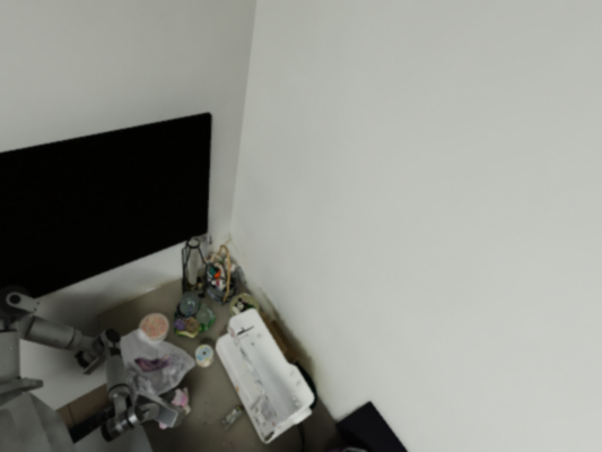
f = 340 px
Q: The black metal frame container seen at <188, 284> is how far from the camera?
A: 56.6 inches
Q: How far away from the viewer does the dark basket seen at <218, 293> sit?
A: 57.1 inches
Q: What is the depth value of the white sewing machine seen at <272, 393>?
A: 40.9 inches
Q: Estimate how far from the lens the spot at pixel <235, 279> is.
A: 58.8 inches
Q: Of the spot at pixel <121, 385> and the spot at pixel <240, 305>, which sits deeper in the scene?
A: the spot at pixel <240, 305>
